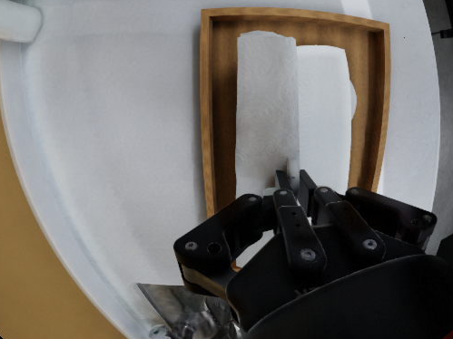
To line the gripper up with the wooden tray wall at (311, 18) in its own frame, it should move 28 millimeters right and 140 millimeters up.
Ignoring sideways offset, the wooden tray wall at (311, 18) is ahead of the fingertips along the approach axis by 43 millimeters.
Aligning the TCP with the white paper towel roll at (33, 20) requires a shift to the left.
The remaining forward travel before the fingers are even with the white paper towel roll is 62 millimeters.
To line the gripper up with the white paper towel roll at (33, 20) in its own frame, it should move 351 millimeters left and 202 millimeters up.
